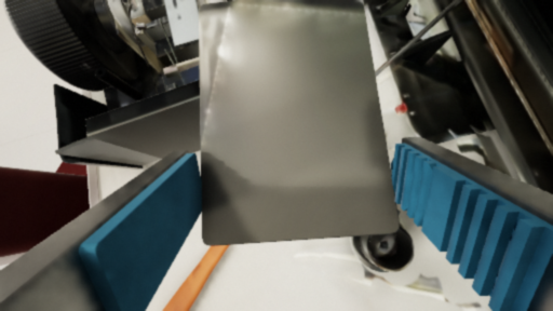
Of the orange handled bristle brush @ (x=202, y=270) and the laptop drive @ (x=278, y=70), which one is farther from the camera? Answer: the orange handled bristle brush
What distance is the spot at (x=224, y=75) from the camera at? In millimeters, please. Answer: 91 mm
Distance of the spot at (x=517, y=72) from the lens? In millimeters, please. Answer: 151 mm
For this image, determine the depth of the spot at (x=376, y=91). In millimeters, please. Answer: 86 mm
